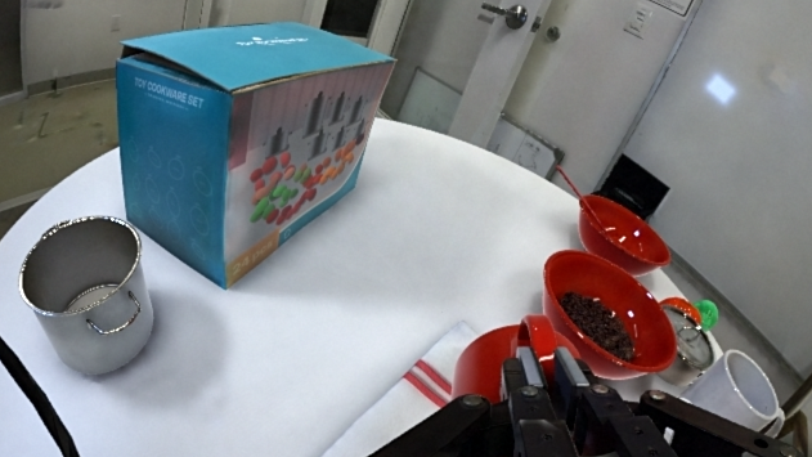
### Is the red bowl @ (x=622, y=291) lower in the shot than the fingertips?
no

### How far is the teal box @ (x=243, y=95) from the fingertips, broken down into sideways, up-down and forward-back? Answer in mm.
165 millimeters left, 137 millimeters up and 64 millimeters forward

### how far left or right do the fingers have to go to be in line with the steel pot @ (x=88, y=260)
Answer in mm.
320 millimeters left

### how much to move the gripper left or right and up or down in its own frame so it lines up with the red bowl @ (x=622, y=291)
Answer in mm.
151 millimeters right and 38 millimeters down

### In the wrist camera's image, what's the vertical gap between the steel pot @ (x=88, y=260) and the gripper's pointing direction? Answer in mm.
39 millimeters up

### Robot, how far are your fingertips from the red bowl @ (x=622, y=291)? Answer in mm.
305 millimeters

